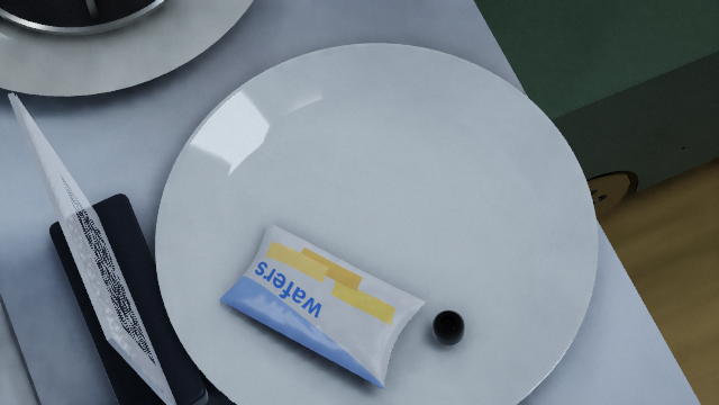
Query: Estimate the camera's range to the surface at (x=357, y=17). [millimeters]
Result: around 1039 millimeters
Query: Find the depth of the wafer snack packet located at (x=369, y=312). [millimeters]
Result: around 918 millimeters
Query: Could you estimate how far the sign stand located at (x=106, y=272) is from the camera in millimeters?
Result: around 841 millimeters
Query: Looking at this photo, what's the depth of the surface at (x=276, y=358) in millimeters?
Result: around 925 millimeters
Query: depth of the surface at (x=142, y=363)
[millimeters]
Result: around 809 millimeters
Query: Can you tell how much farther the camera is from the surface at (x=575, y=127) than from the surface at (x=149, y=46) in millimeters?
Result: around 361 millimeters
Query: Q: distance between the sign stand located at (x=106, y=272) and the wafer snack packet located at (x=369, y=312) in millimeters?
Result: around 169 millimeters
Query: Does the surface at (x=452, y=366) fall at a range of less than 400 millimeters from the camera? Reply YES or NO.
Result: NO
